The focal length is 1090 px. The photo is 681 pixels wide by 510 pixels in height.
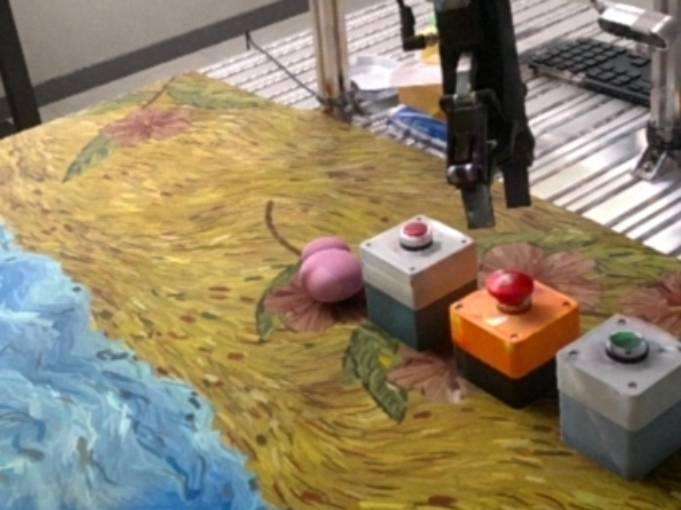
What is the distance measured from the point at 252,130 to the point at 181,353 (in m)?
0.48

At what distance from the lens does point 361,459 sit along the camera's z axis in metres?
0.83

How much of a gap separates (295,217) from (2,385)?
14.16 inches

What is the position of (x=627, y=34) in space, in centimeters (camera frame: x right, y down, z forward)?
(28.3, -21.8, 107.6)

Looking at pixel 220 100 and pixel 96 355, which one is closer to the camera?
pixel 96 355

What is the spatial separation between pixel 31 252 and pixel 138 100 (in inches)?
16.18

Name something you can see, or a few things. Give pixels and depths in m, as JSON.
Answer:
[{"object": "grey button box", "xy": [638, 408], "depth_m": 0.747}, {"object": "orange-topped button box", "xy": [500, 315], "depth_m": 0.862}]

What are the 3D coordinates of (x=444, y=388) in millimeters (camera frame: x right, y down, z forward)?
(85, 109, 895)

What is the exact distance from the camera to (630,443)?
30.05 inches

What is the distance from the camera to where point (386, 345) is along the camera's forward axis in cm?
95.6

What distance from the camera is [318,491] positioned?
80.9cm

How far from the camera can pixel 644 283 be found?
99.3cm

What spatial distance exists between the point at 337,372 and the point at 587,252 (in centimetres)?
28.5

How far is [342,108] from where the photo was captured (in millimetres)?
1375

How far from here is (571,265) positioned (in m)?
1.03

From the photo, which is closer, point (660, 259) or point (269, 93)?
point (660, 259)

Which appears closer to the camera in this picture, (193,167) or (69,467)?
(69,467)

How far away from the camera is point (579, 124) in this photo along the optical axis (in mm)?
1298
